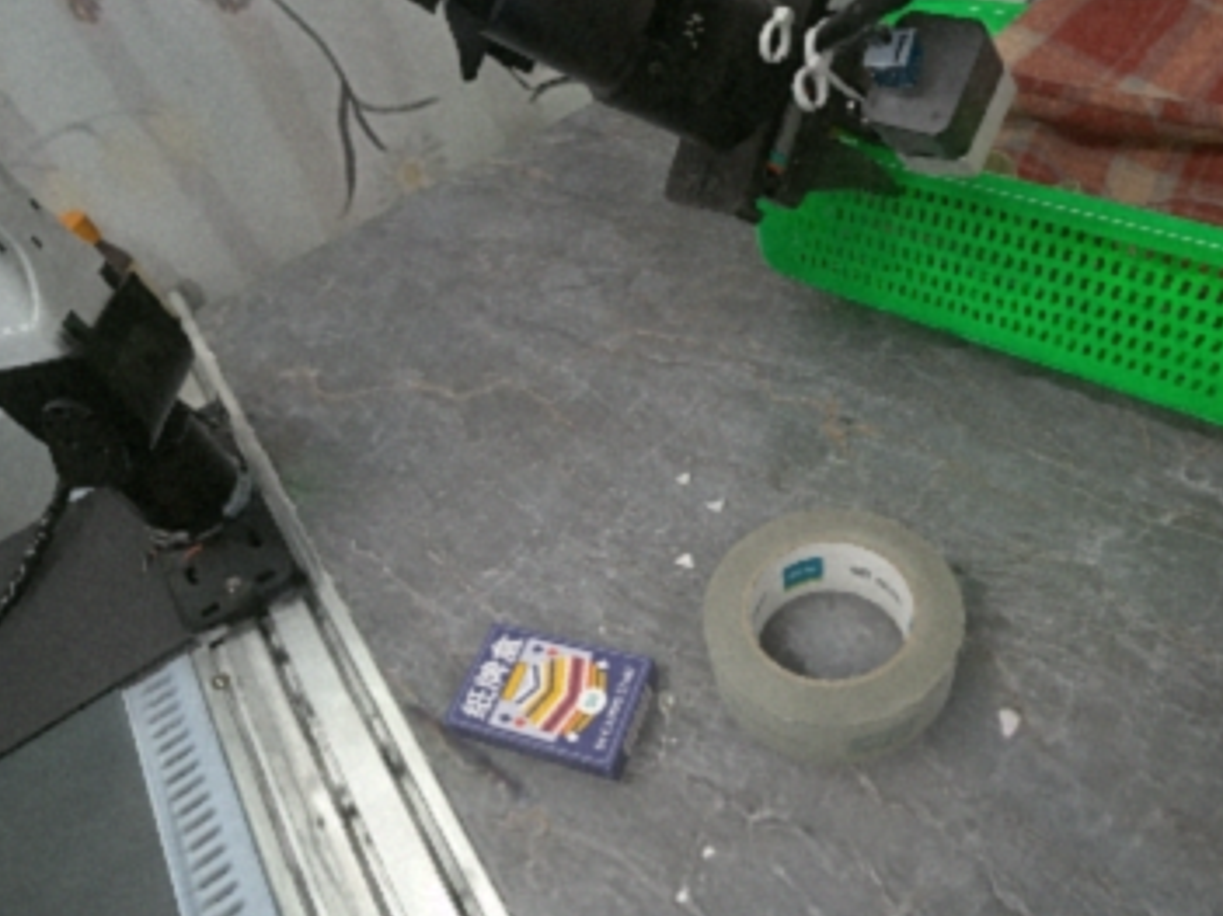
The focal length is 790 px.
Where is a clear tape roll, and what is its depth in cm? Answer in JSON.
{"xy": [743, 593], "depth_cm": 36.8}
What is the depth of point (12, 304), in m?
0.35
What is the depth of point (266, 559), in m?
0.47
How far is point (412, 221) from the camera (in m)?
0.71
